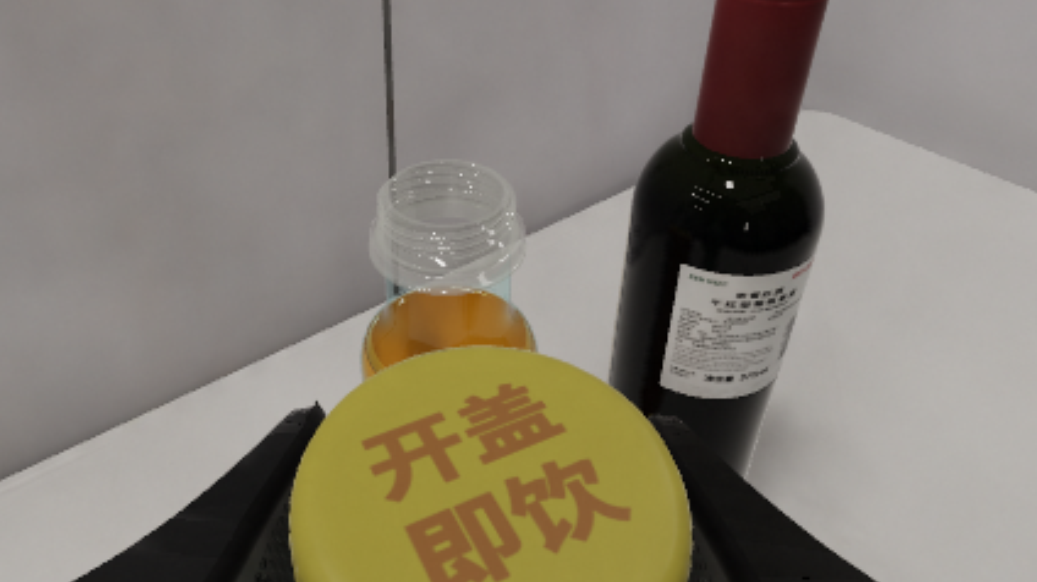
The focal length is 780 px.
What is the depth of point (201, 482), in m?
0.348
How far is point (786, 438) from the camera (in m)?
0.359
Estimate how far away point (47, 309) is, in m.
0.328
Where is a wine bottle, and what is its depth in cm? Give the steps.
Position in the image: (744, 275)
Opposite edges: (638, 180), (821, 237)
Apparent span = sqrt((821 - 638)**2 + (237 - 180)**2) = 192 px
True span ~ 5.8 cm
Distance = focal length * true span / apparent span = 780 * 5.8 / 192 = 23.6 cm
